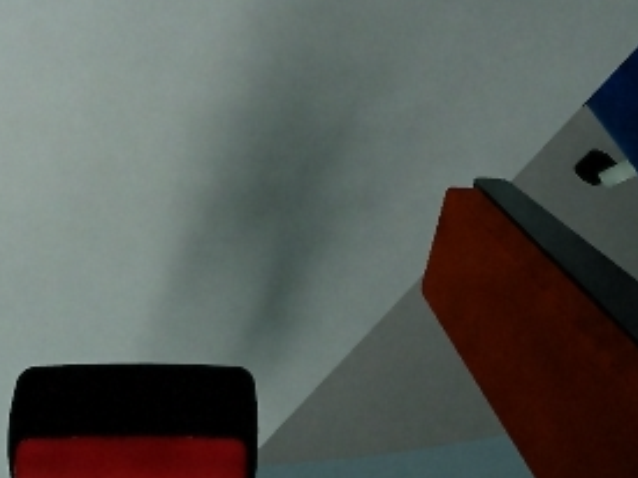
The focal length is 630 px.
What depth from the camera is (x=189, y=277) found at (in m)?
0.297

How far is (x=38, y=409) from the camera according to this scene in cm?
14.2

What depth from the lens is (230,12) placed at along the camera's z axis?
19.4cm

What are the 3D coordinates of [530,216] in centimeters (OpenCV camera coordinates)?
(2.0, -0.2, 6.9)

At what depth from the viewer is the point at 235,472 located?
4.96 inches

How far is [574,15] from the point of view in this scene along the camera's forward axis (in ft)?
0.715

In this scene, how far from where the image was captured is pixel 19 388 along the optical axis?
4.93 inches

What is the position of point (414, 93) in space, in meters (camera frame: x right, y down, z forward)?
(0.031, -0.051, 0.232)

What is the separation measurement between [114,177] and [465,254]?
19.7 cm

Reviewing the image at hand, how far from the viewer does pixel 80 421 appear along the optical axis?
0.140 m

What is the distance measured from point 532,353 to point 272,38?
0.545 feet

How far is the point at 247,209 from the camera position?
0.874 ft

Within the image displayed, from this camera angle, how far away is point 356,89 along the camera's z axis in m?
0.226

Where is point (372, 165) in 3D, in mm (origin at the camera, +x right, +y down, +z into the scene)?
(18, -29, 257)

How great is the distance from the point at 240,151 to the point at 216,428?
119 millimetres
